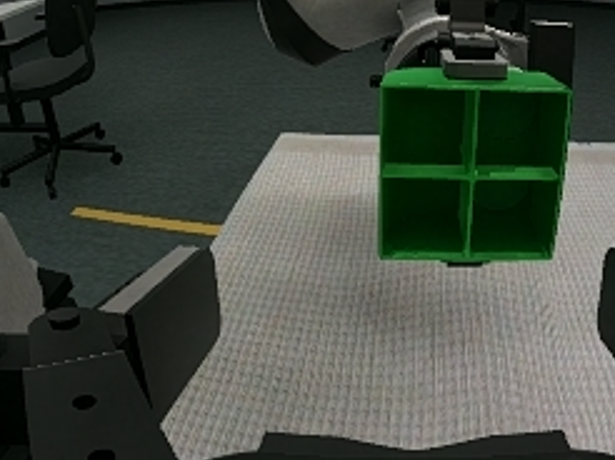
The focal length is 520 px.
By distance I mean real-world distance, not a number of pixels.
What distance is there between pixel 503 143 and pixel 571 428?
26.5 cm

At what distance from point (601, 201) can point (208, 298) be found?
0.595m

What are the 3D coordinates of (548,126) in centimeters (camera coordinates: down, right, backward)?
(-3.7, 8.8, -17.2)

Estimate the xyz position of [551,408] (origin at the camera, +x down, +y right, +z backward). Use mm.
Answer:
(145, 180, -357)

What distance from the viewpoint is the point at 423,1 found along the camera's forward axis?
353 mm

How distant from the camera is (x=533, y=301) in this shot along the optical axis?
0.454 meters

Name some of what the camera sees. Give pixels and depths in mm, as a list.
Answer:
- green block [448,156]: 199 mm

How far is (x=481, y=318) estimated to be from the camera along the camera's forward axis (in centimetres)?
44.7

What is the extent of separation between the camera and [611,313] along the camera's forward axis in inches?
3.72

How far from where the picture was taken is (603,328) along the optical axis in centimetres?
9.9

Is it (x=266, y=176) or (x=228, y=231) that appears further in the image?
(x=266, y=176)

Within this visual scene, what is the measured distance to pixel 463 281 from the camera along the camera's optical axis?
490 mm

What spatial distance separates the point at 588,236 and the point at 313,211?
31.9cm

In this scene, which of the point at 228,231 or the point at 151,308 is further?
the point at 228,231

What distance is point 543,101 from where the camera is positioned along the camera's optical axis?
0.178m

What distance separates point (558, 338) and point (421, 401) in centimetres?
13.7

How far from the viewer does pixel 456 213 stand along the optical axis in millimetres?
210
